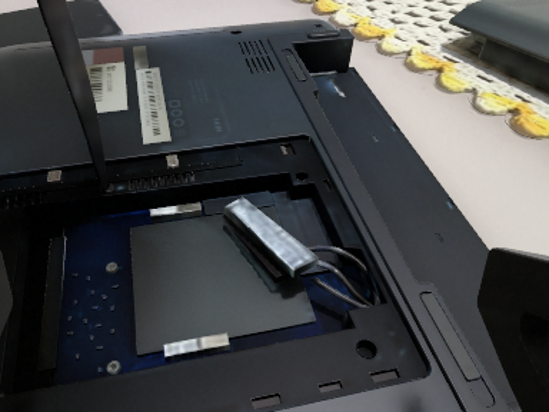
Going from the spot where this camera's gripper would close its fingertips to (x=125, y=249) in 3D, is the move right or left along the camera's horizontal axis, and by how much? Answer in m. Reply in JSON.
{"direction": "left", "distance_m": 0.051}

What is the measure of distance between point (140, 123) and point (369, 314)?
130 mm

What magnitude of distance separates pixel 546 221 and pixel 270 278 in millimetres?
144

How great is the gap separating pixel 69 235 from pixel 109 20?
8.66 inches

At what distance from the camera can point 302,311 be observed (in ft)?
0.519

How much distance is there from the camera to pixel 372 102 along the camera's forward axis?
0.876 feet

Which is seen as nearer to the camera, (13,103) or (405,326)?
(405,326)

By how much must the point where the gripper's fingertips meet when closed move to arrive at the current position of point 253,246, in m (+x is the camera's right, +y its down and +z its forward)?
(-0.001, 0.000, 0.071)

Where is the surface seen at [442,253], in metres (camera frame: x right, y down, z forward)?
(0.067, 0.019, 0.191)

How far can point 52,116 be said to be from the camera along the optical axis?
208 mm

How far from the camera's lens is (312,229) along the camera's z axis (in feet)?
0.603

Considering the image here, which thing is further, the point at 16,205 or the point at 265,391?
the point at 16,205

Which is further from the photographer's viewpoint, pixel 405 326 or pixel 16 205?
pixel 16 205

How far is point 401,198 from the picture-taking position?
8.38 inches

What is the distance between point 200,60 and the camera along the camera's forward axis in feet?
0.818

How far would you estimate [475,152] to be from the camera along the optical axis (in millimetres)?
260

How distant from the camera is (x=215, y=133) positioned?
20.5 cm

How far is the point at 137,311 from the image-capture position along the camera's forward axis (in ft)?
0.506

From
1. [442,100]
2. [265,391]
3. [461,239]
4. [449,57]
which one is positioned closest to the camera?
[265,391]

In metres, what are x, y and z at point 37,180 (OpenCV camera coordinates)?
(-0.096, -0.010, 0.182)

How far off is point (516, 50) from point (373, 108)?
0.377 feet

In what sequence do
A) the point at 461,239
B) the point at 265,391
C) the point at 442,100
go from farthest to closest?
the point at 442,100 → the point at 461,239 → the point at 265,391

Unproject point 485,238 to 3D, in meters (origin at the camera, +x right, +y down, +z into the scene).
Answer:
(0.095, 0.014, 0.216)

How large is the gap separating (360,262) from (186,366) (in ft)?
0.230

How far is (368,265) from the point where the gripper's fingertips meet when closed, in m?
0.077

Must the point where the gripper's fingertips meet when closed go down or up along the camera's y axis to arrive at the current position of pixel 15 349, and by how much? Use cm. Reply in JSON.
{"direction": "down", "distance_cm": 3.0}

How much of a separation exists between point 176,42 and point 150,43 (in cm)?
1.5
